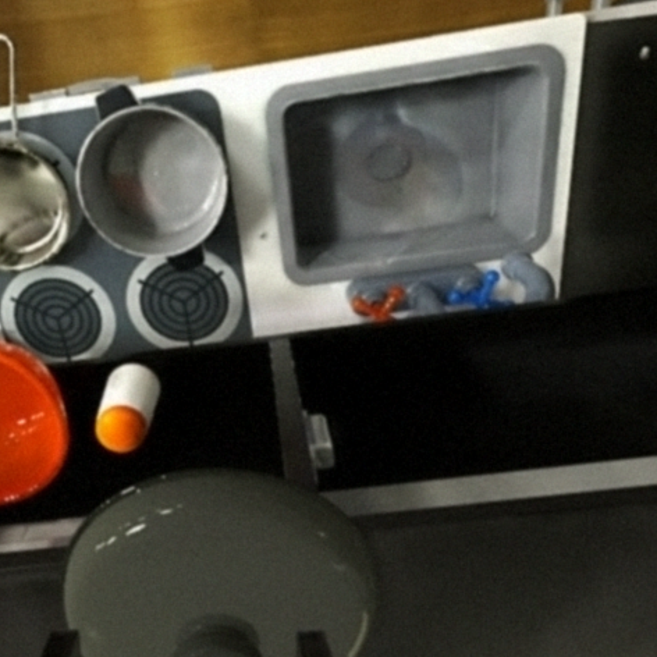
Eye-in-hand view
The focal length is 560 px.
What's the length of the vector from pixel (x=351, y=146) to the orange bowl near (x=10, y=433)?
About 16.5 inches.
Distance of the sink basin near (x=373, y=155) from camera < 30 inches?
Yes.
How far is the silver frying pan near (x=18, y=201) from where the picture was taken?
About 18.5 inches.
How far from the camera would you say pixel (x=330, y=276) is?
About 22.0 inches.
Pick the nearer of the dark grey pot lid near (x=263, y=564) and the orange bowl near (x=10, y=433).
The dark grey pot lid.
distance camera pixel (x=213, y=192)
About 19.7 inches.
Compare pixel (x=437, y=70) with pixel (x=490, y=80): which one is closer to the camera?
Pixel (x=437, y=70).
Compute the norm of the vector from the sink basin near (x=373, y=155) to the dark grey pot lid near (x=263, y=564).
About 19.0 inches.
